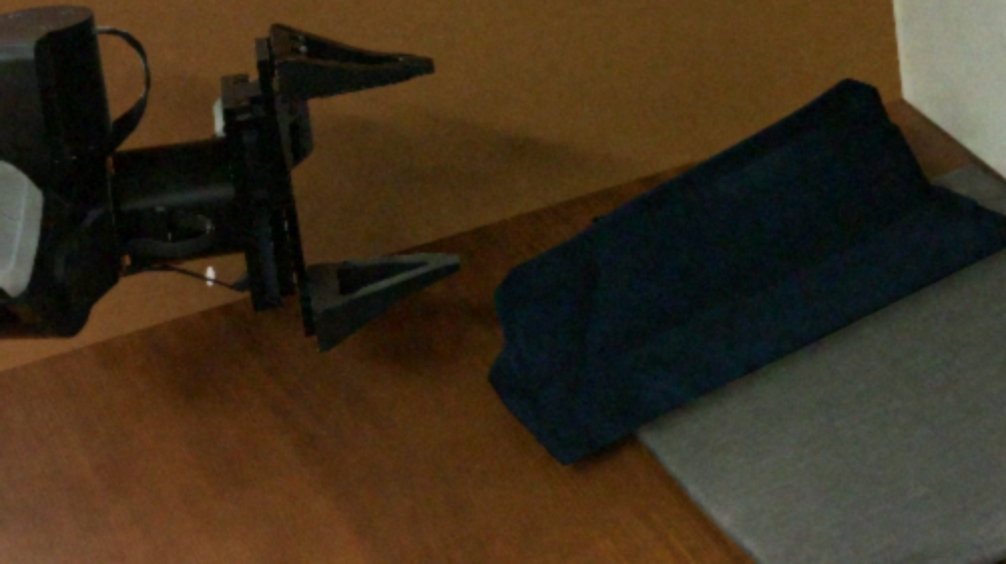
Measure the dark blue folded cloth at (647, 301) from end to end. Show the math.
True span ≈ 26.3 cm
Edge pixels: (489, 381), (919, 166)
Apparent span = √((919 - 489)² + (381 - 166)²) = 481 px
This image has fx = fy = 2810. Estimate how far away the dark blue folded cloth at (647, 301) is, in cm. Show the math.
Distance from the camera = focal length × true span / apparent span = 2810 × 26.3 / 481 = 153.6 cm
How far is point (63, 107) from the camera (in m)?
1.285
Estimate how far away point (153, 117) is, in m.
1.491
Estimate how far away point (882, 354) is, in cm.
138.4
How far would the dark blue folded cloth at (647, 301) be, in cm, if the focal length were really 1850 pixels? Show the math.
Distance from the camera = focal length × true span / apparent span = 1850 × 26.3 / 481 = 101.2 cm
